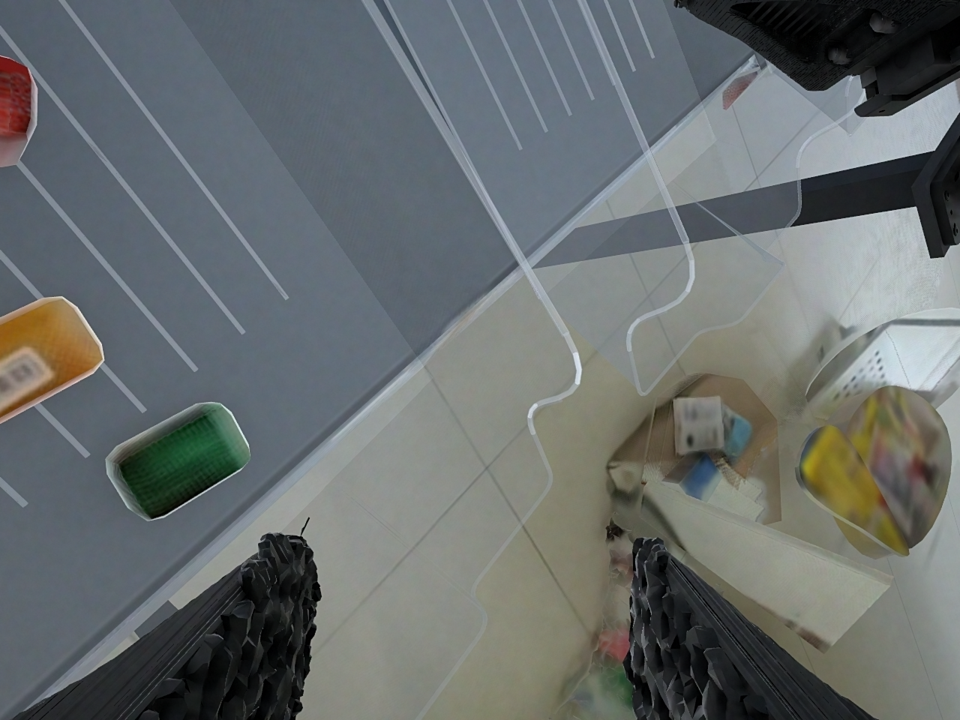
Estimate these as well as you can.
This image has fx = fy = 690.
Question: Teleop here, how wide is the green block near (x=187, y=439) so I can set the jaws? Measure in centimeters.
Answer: 2.6

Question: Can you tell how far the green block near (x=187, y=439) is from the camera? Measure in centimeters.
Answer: 20.3

